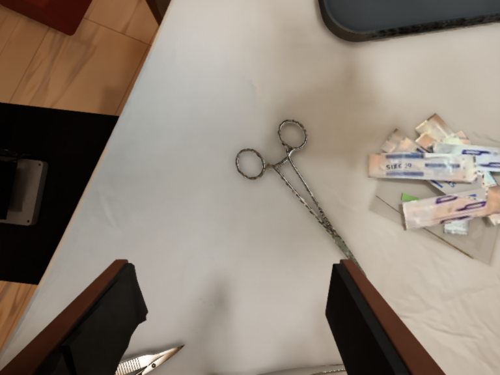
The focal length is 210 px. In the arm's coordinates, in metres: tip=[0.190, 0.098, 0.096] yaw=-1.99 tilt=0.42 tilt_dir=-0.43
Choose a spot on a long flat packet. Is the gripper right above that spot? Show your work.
Long flat packet: pixel (490, 163)
Spot straight below the gripper: (243, 239)
Gap right in the picture ≈ 0.229 m
Gap up in the picture ≈ 0.070 m
Picture right, in the arm's axes = (cos(yaw), sin(yaw)) = (cos(-1.99), sin(-1.99)) = (-0.407, -0.913)
Picture up, in the arm's axes = (-sin(yaw), cos(yaw)) = (0.913, -0.407)
Move = gap right · picture right + gap up · picture up = 0.229 · (-0.407, -0.913) + 0.070 · (0.913, -0.407) = (-0.029, -0.238) m
Target = tip + move = (0.190, 0.098) + (-0.029, -0.238) = (0.161, -0.140) m
Length of the move = √((-0.029)² + (-0.238)²) = 0.240 m
Lined up (within 0.02 m)? 0.240 ≥ 0.02, so no
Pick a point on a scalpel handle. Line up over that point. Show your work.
Scalpel handle: pixel (143, 359)
Spot straight below the gripper: (243, 239)
Gap right in the picture ≈ -0.086 m
Gap up in the picture ≈ -0.102 m
Picture right, in the arm's axes = (cos(yaw), sin(yaw)) = (cos(-1.99), sin(-1.99)) = (-0.407, -0.913)
Picture up, in the arm's axes = (-sin(yaw), cos(yaw)) = (0.913, -0.407)
Move = gap right · picture right + gap up · picture up = -0.086 · (-0.407, -0.913) + (-0.102) · (0.913, -0.407) = (-0.058, 0.120) m
Target = tip + move = (0.190, 0.098) + (-0.058, 0.120) = (0.132, 0.218) m
Length of the move = √((-0.058)² + 0.120²) = 0.133 m
Lined up before moving (within 0.02 m)? 0.133 ≥ 0.02, so no
